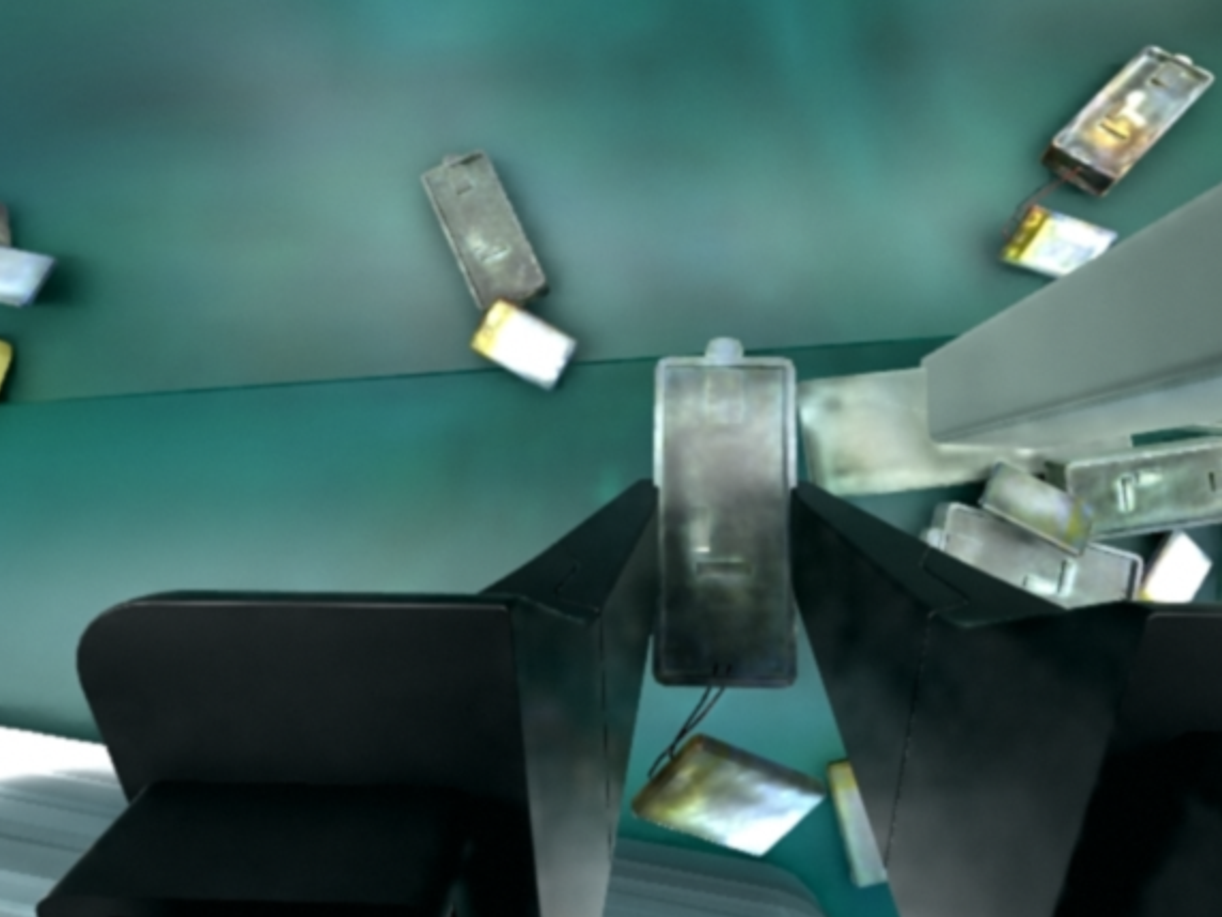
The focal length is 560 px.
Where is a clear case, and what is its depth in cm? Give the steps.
Location: (731, 473)
Edge pixels: (725, 844), (754, 357)
Size in pixels = sqrt((754 - 725)**2 + (844 - 357)**2) = 488 px
Physical size ~ 8.7 cm
Distance = focal length * physical size / size in pixels = 560 * 8.7 / 488 = 10.0 cm
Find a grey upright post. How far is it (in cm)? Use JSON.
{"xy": [1032, 379], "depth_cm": 13.3}
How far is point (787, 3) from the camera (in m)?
0.228
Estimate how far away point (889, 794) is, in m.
0.066
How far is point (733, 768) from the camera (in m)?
0.093
